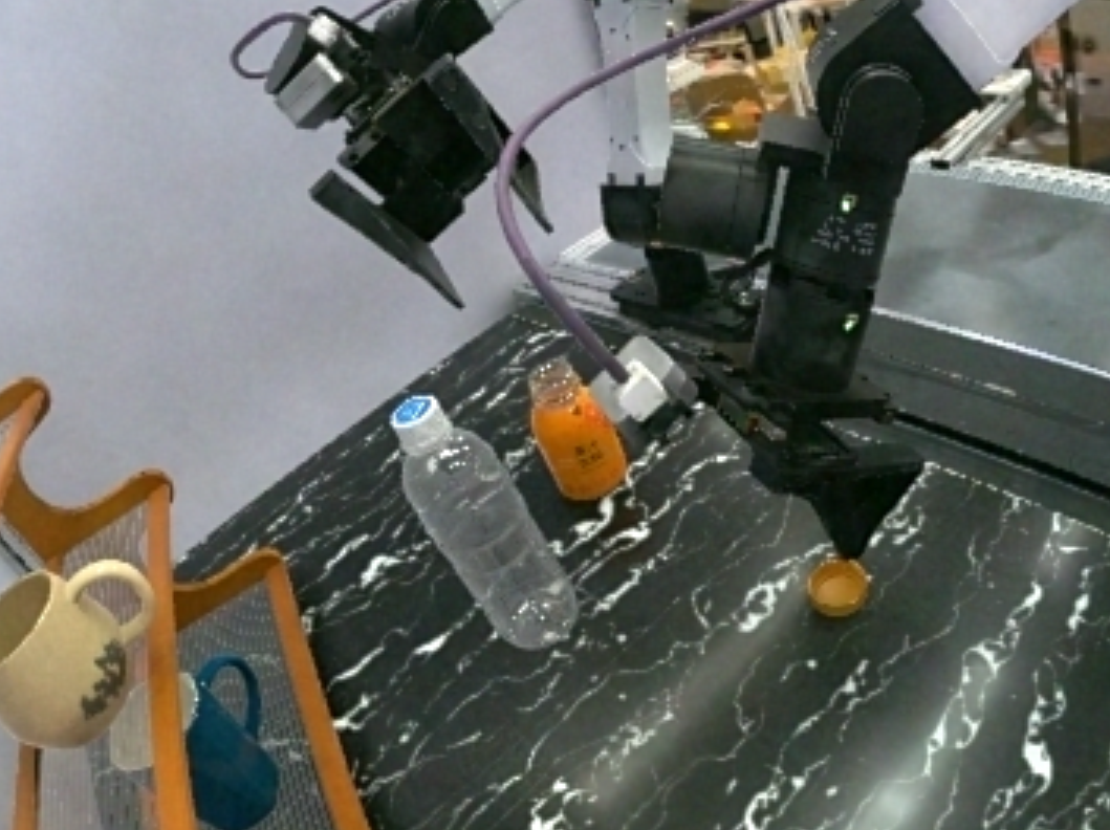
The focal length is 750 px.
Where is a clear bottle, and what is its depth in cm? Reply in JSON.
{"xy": [444, 498], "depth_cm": 44.3}
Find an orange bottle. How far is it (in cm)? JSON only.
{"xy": [580, 438], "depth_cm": 60.5}
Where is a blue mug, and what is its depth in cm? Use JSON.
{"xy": [215, 771], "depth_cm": 42.2}
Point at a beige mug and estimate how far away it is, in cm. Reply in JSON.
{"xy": [61, 668], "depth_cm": 34.9}
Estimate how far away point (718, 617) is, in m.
0.502
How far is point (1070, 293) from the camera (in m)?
0.608
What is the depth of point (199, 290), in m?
0.800
